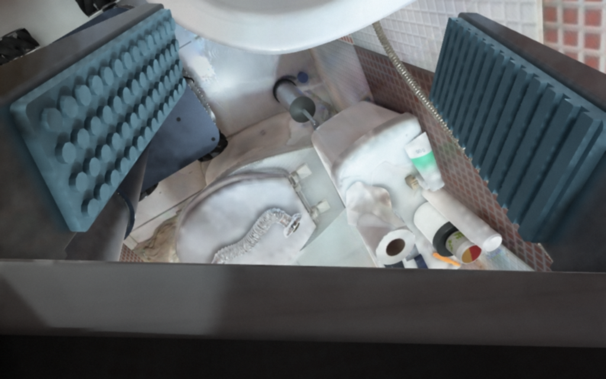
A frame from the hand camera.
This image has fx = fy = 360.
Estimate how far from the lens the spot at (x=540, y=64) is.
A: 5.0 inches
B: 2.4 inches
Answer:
B
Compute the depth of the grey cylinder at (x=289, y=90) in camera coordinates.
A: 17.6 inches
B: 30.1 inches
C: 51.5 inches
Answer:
C
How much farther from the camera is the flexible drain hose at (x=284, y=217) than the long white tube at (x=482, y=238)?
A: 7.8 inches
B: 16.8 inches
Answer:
B
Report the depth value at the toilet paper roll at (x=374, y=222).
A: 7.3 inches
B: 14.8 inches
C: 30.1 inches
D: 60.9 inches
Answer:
C
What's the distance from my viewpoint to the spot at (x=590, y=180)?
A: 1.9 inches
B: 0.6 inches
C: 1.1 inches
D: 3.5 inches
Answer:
A
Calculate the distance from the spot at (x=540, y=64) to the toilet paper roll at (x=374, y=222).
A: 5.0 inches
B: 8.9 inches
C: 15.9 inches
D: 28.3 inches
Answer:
D
